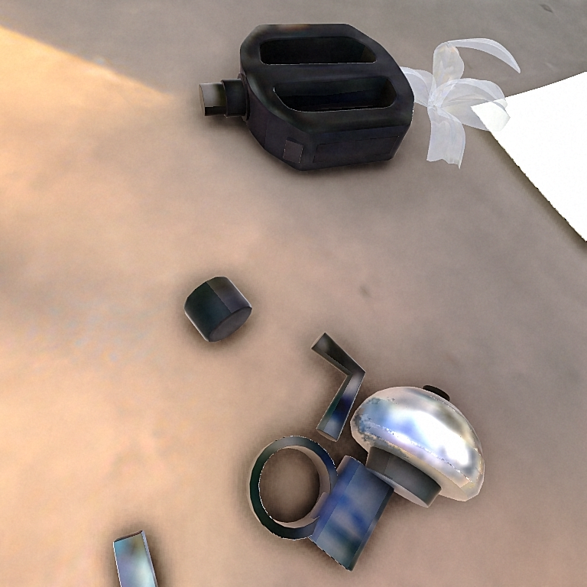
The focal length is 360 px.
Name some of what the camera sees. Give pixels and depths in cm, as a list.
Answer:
- bicycle bell (423, 455): 8.1 cm
- translucent white bow (469, 111): 18.0 cm
- black rubber cap (215, 314): 10.3 cm
- loose black pedal (315, 115): 14.4 cm
- flat metal bar (135, 571): 8.2 cm

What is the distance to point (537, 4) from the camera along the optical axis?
0.296 meters

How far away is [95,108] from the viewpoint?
0.152m

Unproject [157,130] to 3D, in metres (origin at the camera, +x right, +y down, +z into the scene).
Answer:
(-0.058, -0.069, 0.153)

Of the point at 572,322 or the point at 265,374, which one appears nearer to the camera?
the point at 265,374

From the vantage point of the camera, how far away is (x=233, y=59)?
0.607 feet

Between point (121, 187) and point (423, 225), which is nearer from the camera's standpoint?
point (121, 187)

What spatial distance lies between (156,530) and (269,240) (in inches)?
3.82

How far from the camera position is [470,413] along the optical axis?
124mm

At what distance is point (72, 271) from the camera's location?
118mm

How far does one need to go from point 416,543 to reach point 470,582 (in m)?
0.017

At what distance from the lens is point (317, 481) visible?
105mm

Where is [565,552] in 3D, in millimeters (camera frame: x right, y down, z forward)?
(82, 78, 110)

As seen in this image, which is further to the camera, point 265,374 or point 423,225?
point 423,225

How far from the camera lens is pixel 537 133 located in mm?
196

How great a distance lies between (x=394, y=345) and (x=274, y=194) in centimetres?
7.7

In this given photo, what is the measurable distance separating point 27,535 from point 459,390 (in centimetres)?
13.1

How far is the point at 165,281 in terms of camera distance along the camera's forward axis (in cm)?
12.3
